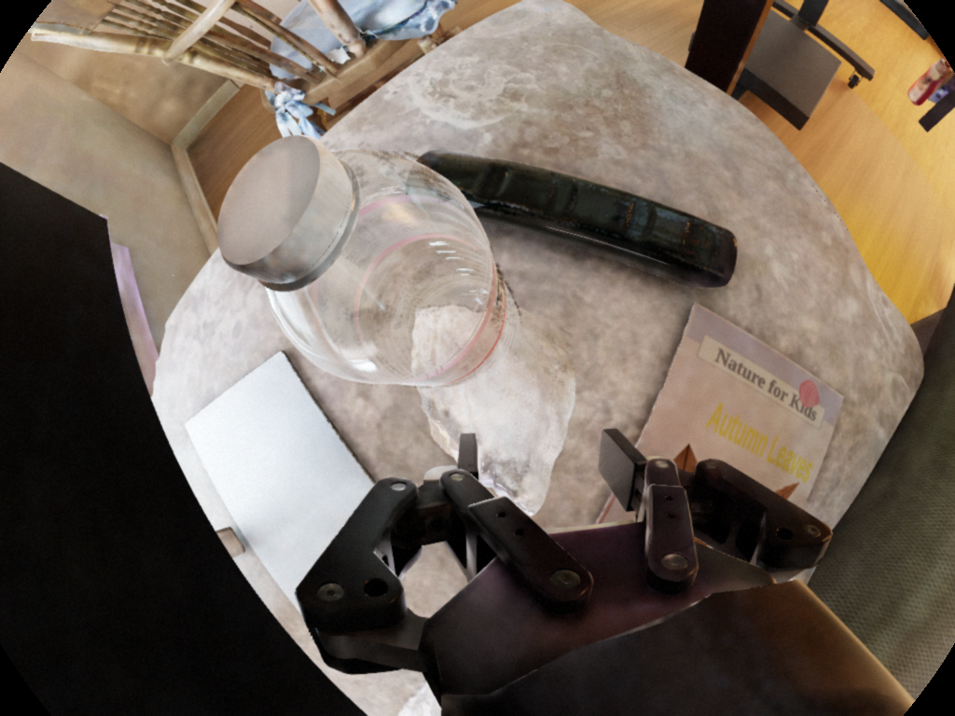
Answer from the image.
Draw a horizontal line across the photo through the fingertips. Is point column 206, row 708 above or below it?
below
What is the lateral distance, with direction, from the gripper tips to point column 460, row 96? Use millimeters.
38 millimeters to the left
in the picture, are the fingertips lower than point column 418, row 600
no
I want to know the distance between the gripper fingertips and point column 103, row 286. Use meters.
0.329 meters
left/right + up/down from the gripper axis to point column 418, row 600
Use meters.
0.070 meters to the left / 0.147 meters down
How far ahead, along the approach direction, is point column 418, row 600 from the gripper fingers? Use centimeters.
4.2 centimeters
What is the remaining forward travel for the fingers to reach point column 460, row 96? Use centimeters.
15.3 centimeters
